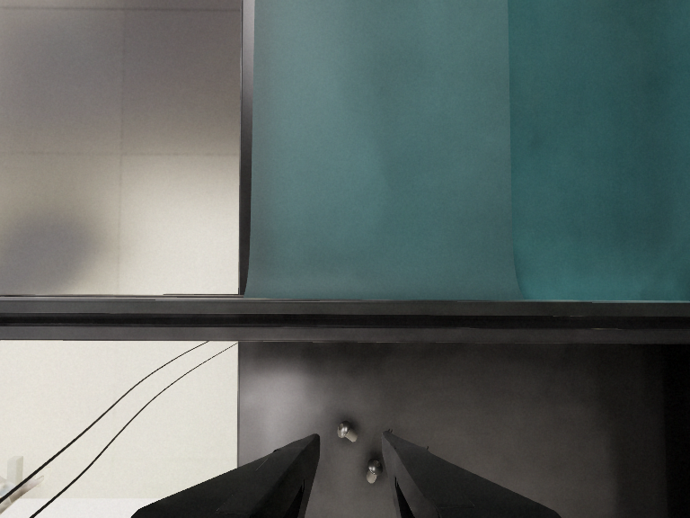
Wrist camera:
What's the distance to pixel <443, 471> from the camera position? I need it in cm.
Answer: 7.4
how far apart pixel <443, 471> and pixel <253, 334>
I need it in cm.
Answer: 9.0
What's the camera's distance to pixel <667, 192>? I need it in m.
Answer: 0.141
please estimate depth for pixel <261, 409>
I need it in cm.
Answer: 14.3
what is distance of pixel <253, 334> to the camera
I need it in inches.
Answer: 4.9
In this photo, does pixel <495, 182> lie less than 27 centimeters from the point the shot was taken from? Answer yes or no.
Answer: yes
